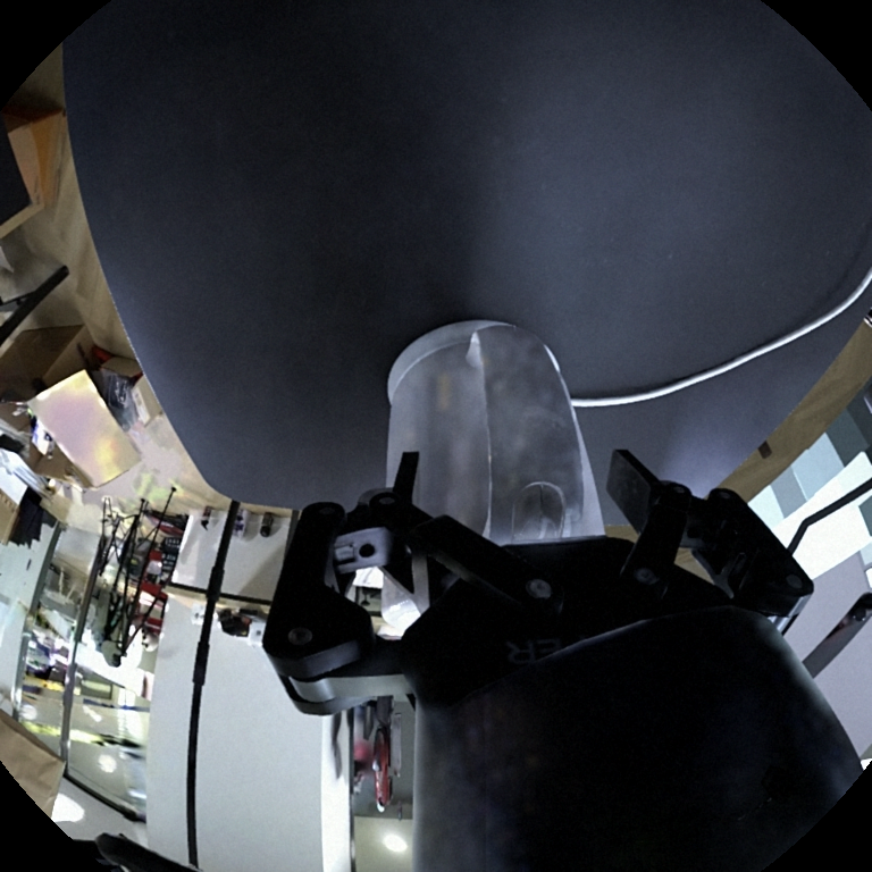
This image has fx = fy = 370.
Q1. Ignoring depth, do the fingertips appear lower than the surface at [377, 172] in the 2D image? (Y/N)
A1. Y

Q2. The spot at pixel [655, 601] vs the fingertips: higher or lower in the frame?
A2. lower

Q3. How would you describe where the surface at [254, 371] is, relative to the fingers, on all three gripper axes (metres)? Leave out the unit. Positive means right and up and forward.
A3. [-0.184, +0.019, +0.115]

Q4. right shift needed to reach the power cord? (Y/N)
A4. Y

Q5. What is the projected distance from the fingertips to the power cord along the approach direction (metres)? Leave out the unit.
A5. 0.113

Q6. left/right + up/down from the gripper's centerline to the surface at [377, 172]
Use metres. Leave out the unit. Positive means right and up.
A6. [-0.068, +0.143]

